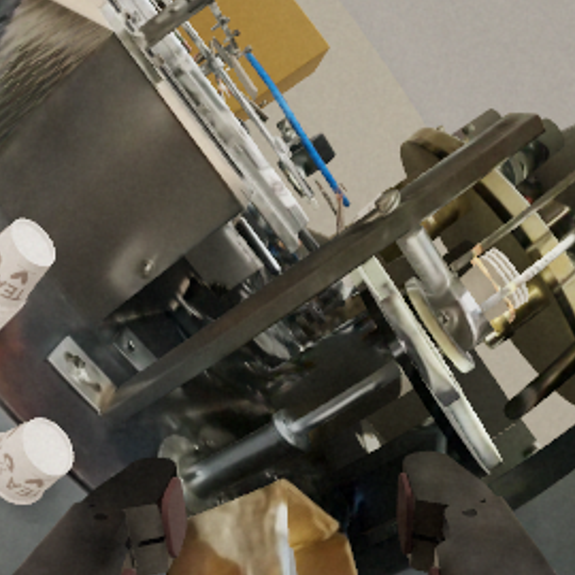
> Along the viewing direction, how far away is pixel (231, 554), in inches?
10.1 inches from the camera.
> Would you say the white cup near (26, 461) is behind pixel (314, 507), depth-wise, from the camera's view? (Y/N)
N
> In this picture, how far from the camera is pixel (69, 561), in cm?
I'd say 9.9 centimeters.
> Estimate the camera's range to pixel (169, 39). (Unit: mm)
About 393 millimeters.
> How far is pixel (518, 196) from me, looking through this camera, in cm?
Close to 38.3 centimeters.
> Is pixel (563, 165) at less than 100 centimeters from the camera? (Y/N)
Y
